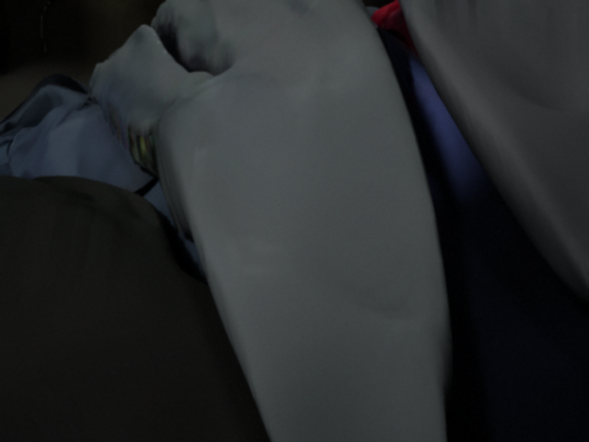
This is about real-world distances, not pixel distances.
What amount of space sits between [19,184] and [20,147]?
204 mm

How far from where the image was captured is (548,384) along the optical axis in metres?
0.300

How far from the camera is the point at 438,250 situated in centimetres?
27.4

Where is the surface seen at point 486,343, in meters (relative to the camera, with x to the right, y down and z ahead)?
(0.081, 0.052, 0.295)

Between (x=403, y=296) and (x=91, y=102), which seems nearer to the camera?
(x=403, y=296)

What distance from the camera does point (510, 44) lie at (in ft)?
1.029

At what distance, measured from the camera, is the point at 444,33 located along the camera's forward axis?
0.297 meters

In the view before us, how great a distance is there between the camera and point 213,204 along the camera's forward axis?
0.274 meters

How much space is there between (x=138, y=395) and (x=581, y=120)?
218 mm

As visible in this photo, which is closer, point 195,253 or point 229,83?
point 229,83

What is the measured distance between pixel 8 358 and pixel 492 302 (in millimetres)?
195

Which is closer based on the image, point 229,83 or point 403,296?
point 403,296

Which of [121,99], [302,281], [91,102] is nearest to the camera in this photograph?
[302,281]

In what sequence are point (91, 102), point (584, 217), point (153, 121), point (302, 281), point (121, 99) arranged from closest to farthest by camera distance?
1. point (302, 281)
2. point (584, 217)
3. point (153, 121)
4. point (121, 99)
5. point (91, 102)

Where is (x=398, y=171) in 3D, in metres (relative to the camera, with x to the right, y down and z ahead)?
(0.042, -0.020, 0.280)

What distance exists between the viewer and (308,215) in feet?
0.903

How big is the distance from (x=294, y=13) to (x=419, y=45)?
6.0 cm

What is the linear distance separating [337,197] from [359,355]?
2.46 inches

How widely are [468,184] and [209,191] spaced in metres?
0.125

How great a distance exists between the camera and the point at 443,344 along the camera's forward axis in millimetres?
264

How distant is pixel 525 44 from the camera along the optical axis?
317 millimetres

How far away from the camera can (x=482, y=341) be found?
0.295m

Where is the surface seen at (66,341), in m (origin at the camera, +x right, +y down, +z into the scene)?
(-0.086, 0.046, 0.265)
